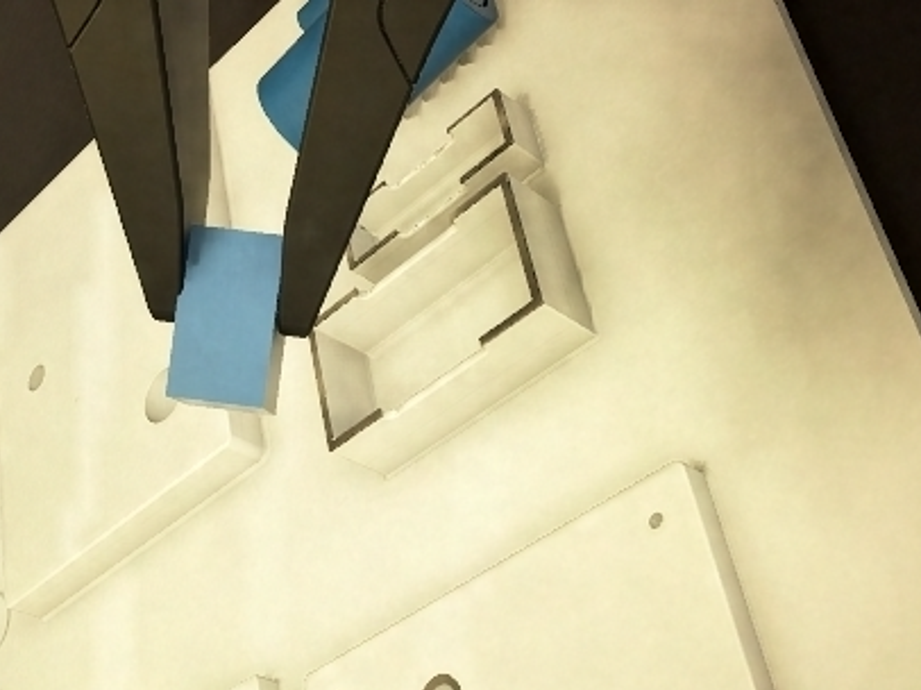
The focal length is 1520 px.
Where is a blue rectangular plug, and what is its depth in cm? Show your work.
Position in the image: (239, 314)
Endpoints: (220, 408), (242, 229)
Size in the image = √((242 - 220)² + (408 - 229)²) = 180 px
True size ≈ 2.1 cm
Distance from the camera = focal length · true size / size in the image = 1520 · 2.1 / 180 = 17.7 cm
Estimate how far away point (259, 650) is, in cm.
39.4
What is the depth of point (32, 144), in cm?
58.6
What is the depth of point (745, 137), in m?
0.323
